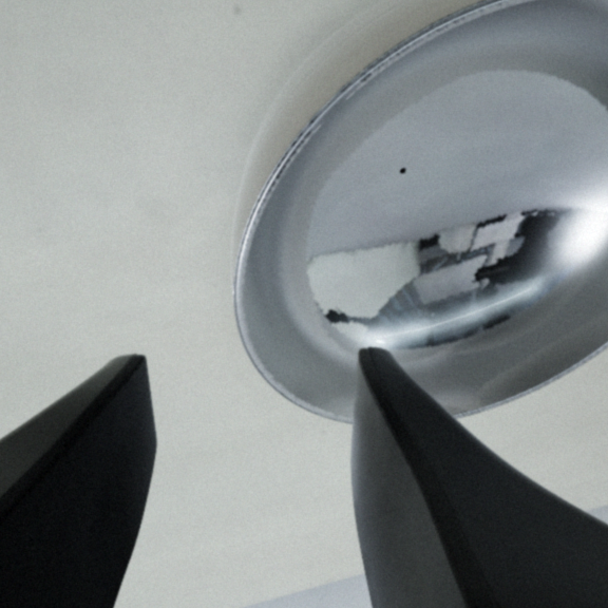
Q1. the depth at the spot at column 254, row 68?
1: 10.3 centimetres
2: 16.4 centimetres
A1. 2

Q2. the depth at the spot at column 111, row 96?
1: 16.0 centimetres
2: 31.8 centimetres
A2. 1

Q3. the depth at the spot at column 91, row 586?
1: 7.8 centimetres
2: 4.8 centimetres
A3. 1

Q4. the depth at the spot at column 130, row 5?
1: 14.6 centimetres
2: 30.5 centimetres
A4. 1

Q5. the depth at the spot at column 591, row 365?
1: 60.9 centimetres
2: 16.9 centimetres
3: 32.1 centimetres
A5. 3

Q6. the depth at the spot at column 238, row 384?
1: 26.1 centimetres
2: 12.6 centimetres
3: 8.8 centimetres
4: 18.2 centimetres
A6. 1

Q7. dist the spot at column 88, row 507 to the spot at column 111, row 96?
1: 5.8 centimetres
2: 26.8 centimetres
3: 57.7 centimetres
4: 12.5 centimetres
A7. 4

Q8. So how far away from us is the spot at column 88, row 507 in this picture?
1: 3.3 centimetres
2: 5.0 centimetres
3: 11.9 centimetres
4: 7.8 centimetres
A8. 4

